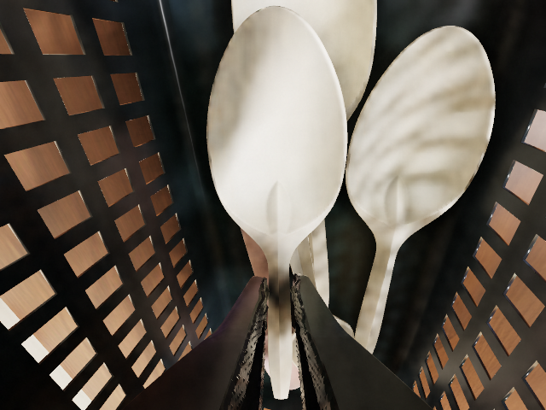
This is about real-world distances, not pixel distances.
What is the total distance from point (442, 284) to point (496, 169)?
0.162 feet

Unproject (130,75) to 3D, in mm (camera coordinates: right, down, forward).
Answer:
(-55, -50, 96)

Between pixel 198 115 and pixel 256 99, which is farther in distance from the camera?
pixel 198 115

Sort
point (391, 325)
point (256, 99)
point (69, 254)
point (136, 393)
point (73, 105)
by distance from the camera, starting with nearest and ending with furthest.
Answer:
1. point (256, 99)
2. point (136, 393)
3. point (73, 105)
4. point (391, 325)
5. point (69, 254)

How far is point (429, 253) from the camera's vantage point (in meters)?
0.102

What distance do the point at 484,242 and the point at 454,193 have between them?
0.037 meters

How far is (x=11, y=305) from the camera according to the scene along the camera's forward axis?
0.223 m

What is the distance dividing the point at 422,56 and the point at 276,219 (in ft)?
0.185

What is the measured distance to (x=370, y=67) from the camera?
0.216 feet

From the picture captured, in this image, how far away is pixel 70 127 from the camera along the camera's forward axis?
0.058 metres

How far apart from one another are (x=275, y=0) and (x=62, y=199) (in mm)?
148

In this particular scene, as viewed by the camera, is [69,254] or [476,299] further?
[69,254]

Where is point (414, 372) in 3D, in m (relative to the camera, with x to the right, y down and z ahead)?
(0.068, 0.081, 0.120)

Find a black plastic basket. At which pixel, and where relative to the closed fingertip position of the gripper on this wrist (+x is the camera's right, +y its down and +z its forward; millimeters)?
(215, 248), offset (-32, -10, 30)

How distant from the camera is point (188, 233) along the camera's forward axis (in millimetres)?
107

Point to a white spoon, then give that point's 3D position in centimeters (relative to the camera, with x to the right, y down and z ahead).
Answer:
(447, 101), at (4.8, -2.8, 6.8)

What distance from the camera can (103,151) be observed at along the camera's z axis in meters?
0.116

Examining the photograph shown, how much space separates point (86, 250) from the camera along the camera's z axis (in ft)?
0.518

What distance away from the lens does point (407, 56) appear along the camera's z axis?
0.197 ft
